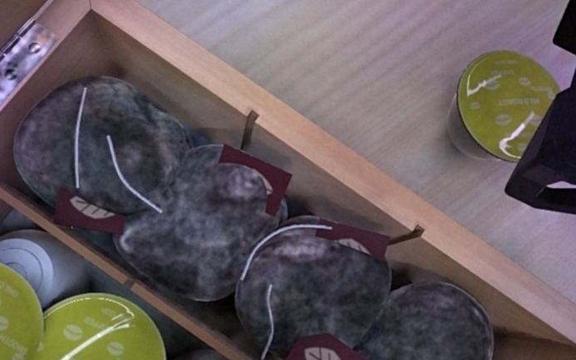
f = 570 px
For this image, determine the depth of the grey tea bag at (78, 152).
The depth is 194 mm.
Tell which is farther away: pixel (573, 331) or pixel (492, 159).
Pixel (492, 159) is further.
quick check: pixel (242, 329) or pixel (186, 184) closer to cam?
That's pixel (186, 184).
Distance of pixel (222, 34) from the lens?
281 mm from the camera.
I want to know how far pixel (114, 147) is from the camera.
About 198 mm from the camera.
